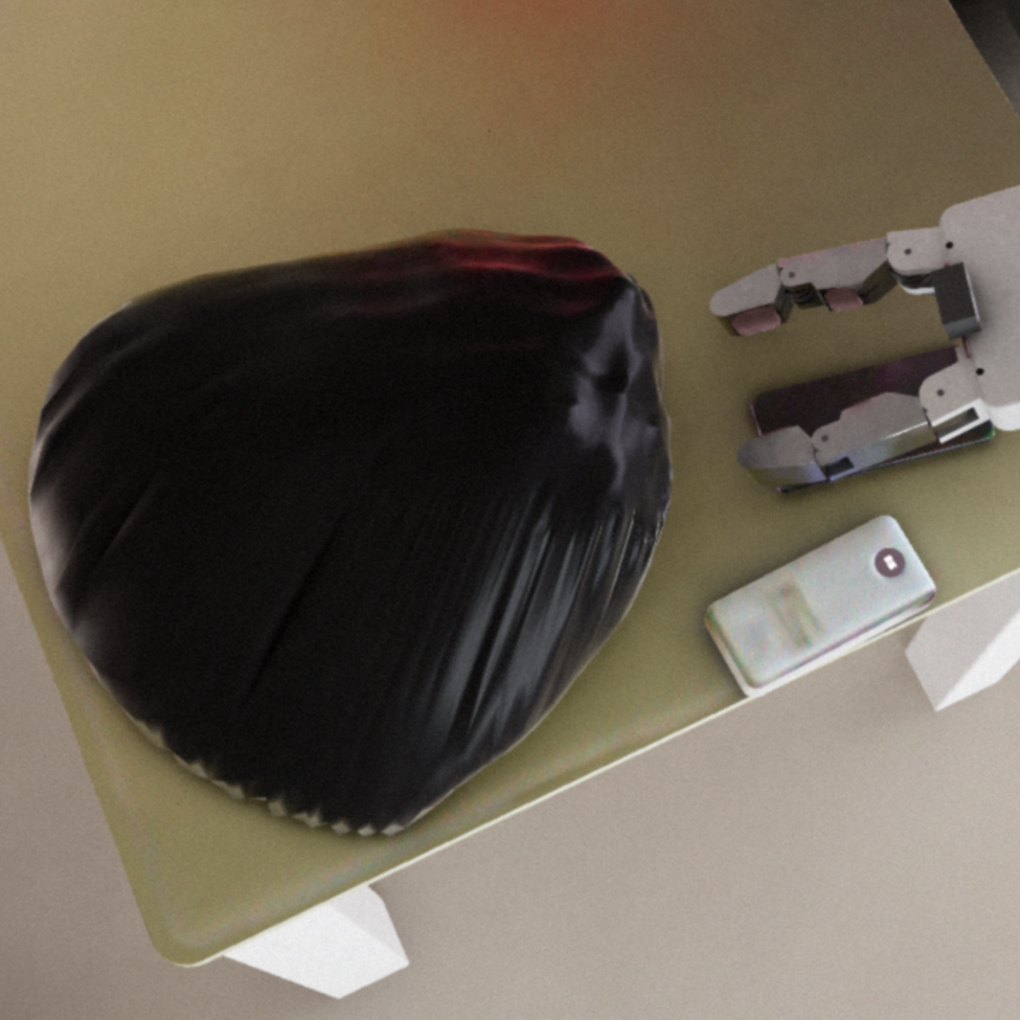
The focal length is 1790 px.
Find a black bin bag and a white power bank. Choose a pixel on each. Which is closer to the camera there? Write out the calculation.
Black bin bag: at (468, 421), depth ≈ 104.9 cm
White power bank: at (758, 641), depth ≈ 119.7 cm
Depths: 104.9 < 119.7
Closer: black bin bag
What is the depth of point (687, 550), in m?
1.241
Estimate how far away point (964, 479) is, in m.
1.270
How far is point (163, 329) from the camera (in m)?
1.115
